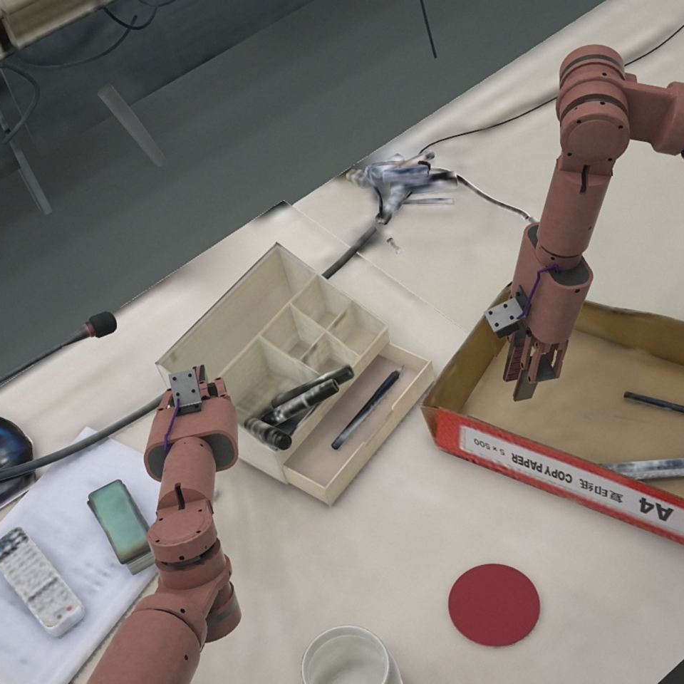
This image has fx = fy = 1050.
Width of the red round coaster please. In cm, please. Roughly is fine. Number only.
=> 9
The white remote control: how wide? In cm, please. Roughly is fine. Number only.
=> 5
What distance is the green whiteboard eraser from the camera at? In cm, please. Roughly is fine. Number only.
=> 118
